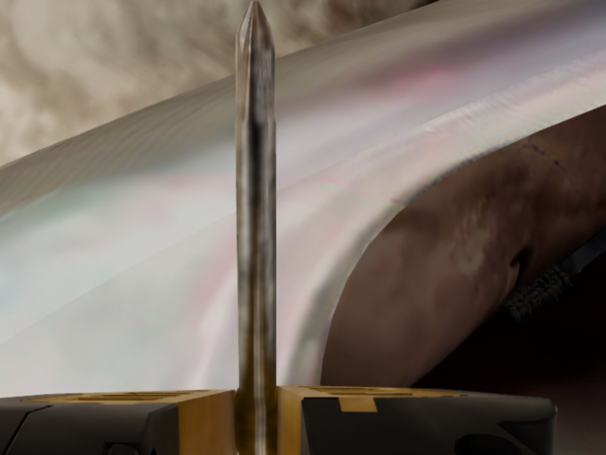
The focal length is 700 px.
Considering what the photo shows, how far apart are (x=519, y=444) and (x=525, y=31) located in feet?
0.38

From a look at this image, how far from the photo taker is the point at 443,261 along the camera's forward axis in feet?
1.19

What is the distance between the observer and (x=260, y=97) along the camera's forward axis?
110mm

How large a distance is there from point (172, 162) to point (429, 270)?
218 mm

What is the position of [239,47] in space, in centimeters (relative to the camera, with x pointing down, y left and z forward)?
(-2.8, 1.0, 11.0)

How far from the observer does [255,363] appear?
0.12m

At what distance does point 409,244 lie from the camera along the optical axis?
34.4 centimetres

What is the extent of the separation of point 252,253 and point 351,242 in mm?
51

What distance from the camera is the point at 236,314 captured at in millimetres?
165

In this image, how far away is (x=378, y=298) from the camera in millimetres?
337

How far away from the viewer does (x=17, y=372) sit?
0.17 meters

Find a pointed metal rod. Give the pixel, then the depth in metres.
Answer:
(259, 389), 0.122 metres

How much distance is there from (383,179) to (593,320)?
314 millimetres

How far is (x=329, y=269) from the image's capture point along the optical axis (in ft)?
0.54

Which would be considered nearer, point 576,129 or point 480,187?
point 480,187

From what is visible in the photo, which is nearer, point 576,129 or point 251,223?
point 251,223

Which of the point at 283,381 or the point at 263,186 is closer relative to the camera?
the point at 263,186

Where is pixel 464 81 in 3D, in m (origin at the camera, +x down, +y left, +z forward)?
(-0.032, -0.035, 0.153)
